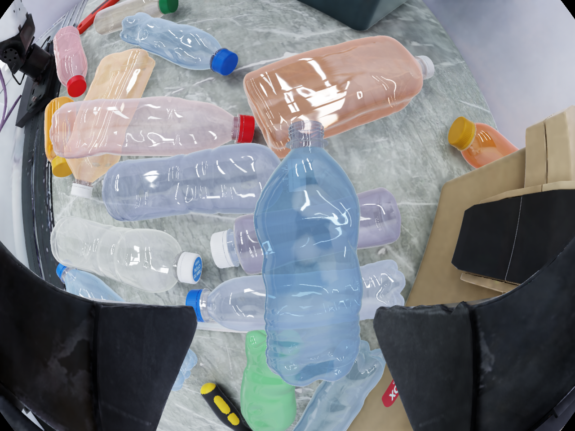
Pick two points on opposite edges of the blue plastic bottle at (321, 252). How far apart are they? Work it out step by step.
Actual size ≈ 6.9 cm
Opposite edges: (263, 255), (357, 251)
Apparent size = sqrt((357 - 263)^2 + (255 - 251)^2) = 94 px
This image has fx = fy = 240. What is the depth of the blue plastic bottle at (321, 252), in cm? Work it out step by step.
Distance = focal length * actual size / apparent size = 240 * 6.9 / 94 = 17.6 cm
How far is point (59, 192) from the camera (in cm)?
25.6
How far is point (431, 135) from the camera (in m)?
0.250
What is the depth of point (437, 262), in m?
0.203
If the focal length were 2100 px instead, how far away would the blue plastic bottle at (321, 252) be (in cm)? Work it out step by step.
Distance = focal length * actual size / apparent size = 2100 * 6.9 / 94 = 154.1 cm
